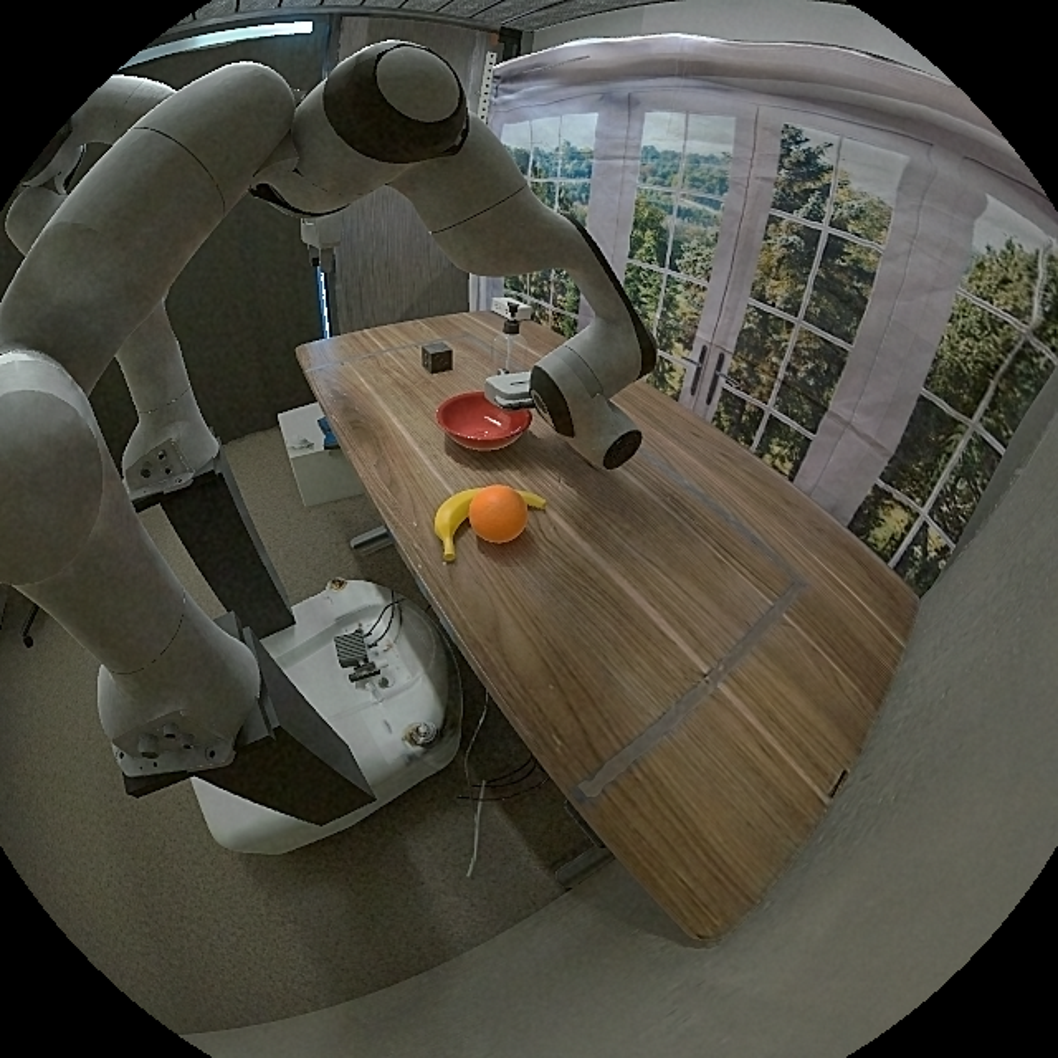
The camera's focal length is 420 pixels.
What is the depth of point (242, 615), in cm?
83.8
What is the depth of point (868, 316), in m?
0.517
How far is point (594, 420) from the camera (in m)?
0.514
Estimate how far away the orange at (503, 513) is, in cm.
52.9
